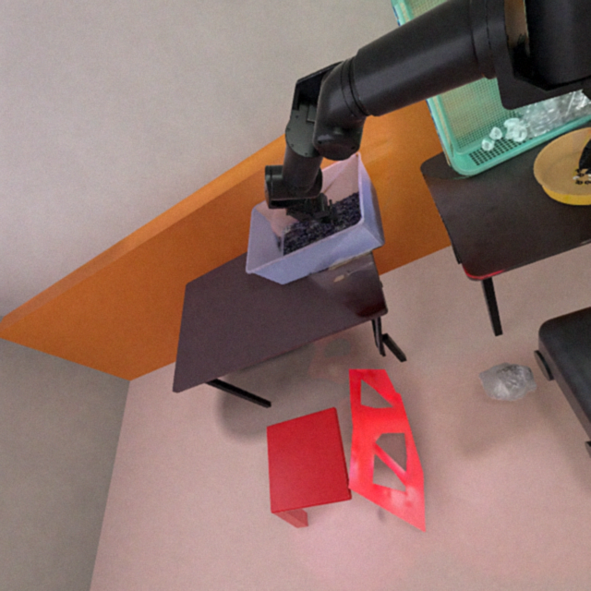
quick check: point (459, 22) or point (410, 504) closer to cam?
point (459, 22)
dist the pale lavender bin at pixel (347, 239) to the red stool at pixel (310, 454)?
about 0.691 meters
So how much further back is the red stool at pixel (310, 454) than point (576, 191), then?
about 0.313 meters
